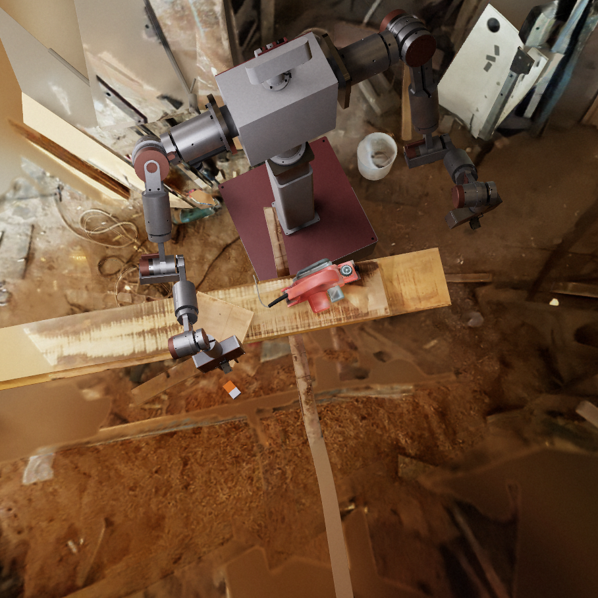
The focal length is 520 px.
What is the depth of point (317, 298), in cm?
176.5
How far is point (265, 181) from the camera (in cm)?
252.1
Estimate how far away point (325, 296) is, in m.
1.777
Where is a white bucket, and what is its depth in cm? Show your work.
Position in the image: (375, 152)
Edge pixels: (377, 132), (377, 179)
Apparent size = 179 − 132 = 47 px
Physical size ≈ 24.1 cm
Depth = focal length × physical size ÷ apparent size = 520 × 24.1 ÷ 47 = 266.6 cm
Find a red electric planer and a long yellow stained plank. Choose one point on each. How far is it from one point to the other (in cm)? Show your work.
Red electric planer: at (313, 284), depth ≈ 169.9 cm
Long yellow stained plank: at (132, 326), depth ≈ 189.7 cm
Offset across the image ≈ 65.6 cm
Depth offset = 189.7 − 169.9 = 19.8 cm
Distance = √(offset across the image² + depth offset²) = √(65.6² + 19.8²) = 68.5 cm
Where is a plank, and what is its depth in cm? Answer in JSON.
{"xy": [407, 280], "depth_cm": 183.3}
